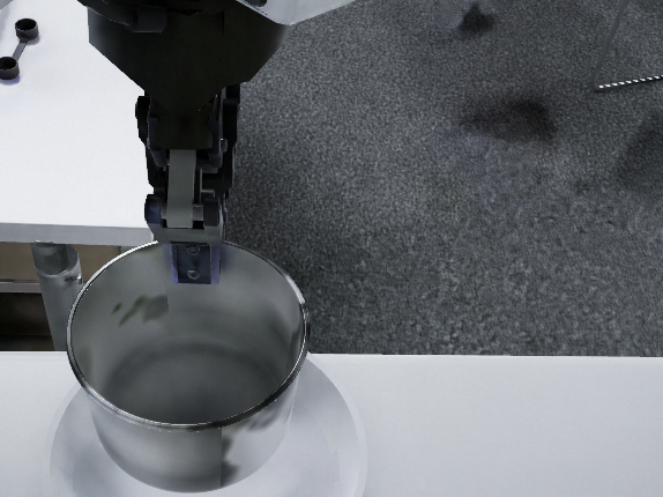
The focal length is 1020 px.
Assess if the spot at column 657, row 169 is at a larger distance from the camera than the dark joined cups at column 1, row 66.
Yes.
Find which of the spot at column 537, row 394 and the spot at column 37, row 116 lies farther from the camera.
The spot at column 37, row 116.
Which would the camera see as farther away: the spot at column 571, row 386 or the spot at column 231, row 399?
The spot at column 571, row 386.
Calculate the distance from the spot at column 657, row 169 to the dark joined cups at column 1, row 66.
145.9 centimetres.
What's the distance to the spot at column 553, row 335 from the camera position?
177.4 centimetres.
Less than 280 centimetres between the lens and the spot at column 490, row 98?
Yes.
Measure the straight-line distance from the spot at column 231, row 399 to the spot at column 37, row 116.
56.1 centimetres.
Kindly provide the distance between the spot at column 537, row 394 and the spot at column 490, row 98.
165.5 centimetres.
